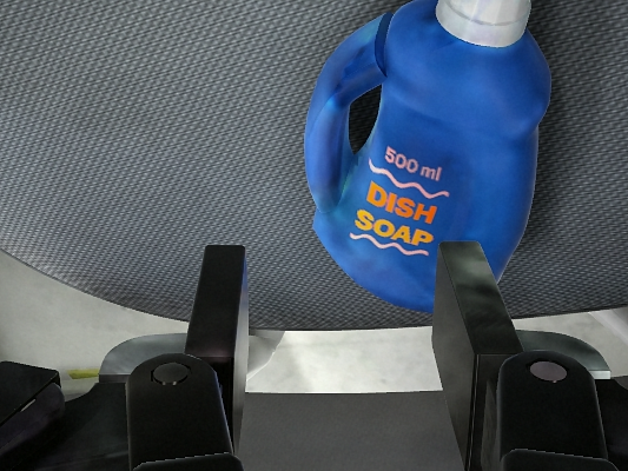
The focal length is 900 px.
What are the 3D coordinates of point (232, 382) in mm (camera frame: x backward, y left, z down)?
(-126, 11, 21)

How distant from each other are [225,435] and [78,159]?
9.81 inches

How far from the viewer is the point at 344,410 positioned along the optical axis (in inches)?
14.57

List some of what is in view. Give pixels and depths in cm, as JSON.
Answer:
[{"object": "blue bottle", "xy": [464, 152], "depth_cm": 25.2}]

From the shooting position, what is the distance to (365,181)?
27.5 cm

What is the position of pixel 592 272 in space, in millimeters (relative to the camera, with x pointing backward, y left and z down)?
(-333, -102, 14)

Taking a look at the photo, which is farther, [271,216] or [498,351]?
[271,216]

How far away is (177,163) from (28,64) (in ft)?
0.204

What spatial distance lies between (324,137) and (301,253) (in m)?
0.093

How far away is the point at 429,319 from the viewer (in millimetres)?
377

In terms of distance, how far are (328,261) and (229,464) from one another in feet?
0.851

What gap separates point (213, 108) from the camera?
31.1 cm

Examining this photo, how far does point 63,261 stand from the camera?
38.1 cm

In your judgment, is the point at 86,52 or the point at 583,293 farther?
the point at 583,293

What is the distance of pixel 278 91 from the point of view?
30.2 cm

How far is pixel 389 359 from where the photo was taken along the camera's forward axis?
1068 mm

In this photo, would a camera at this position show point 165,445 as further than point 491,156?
No

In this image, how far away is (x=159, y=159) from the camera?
33.0 cm
